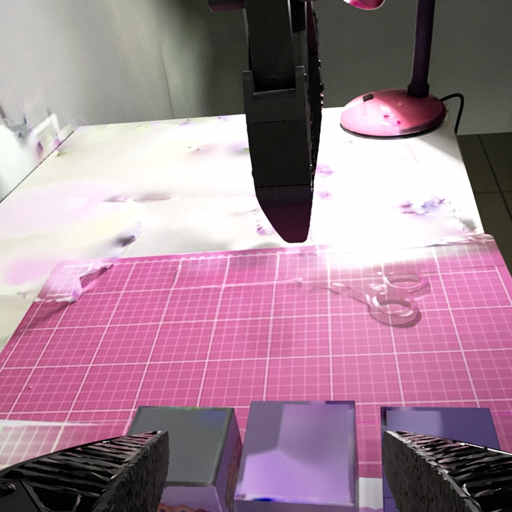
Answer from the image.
[request] Determine whether the gripper is lined up with the spot at <176, 427> to a tolerance of 50 mm. Write 1 for yes and 0 for no.
[reply] 0
[request] Figure out whether the spot at <153, 381> lies left or right of the hand.
[reply] Left, that's it.
[request] With a tolerance of 38 mm, is the gripper pointed at the spot at <274, 155>? Write 1 for yes and 0 for no.
[reply] 0
[request] Along the approach direction, how far must the gripper still advance to reach the spot at <274, 155> (millimetres)?
[reply] I'd say 99 mm.
